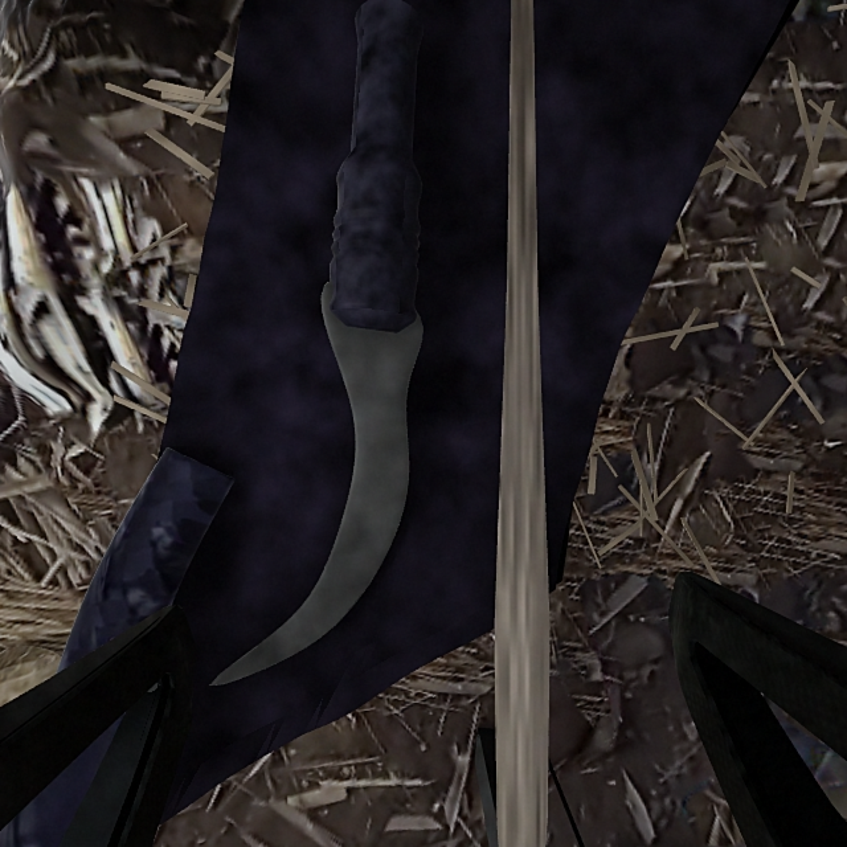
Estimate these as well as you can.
| the long wooden stick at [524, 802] vs the spot at [590, 33] nearest fingers | the long wooden stick |
| pre-approach TCP alignment for the curved blade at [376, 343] | left 2 centimetres; up 2 centimetres |
| sideways offset of the spot at [208, 395] from fingertips | left 10 centimetres |
| the spot at [381, 503] L/R of the gripper | left |
